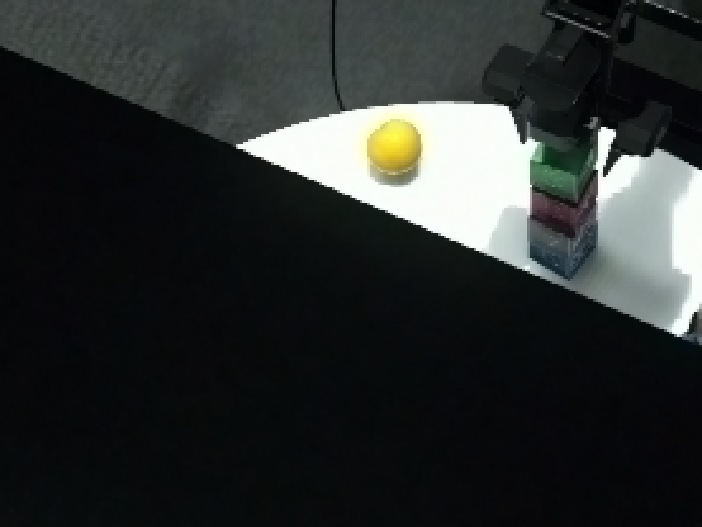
Question: am i right that the point at <416, 97> is further from camera than the point at <272, 404>
Answer: yes

Question: How much is the distance from the point at <196, 340> to the point at <186, 500>? Reply in plain English.
Answer: It comes to 0.7 ft.

Question: is the point at <133, 338> closer than 7 ft to the camera
Answer: yes

Question: please estimate depth for the point at <396, 497>
Reply in plain English.
Answer: The camera is 4.7 ft from the point at <396, 497>.

Question: Tell me the distance between the camera and the point at <188, 480>. Reply in plain English.
Answer: 5.1 ft.

Question: I'd like the distance from the camera to the point at <196, 340>. Reply in plain English.
Answer: Depth: 4.5 ft.

Question: For this image, determine the depth of the point at <186, 500>. Reply in plain English.
Answer: I'd estimate 5.1 ft.

